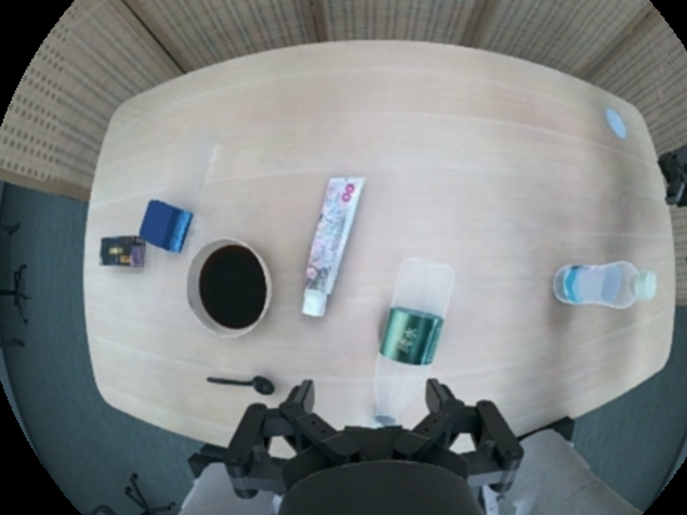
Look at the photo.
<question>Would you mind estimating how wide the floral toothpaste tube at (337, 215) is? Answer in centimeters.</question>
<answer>About 3.8 centimeters</answer>
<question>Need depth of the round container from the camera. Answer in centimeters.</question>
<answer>About 30.1 centimeters</answer>
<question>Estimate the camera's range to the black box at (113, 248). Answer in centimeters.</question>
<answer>About 31.1 centimeters</answer>
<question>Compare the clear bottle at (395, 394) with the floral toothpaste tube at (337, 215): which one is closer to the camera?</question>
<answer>The clear bottle</answer>
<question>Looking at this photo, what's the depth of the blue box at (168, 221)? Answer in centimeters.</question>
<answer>About 29.5 centimeters</answer>
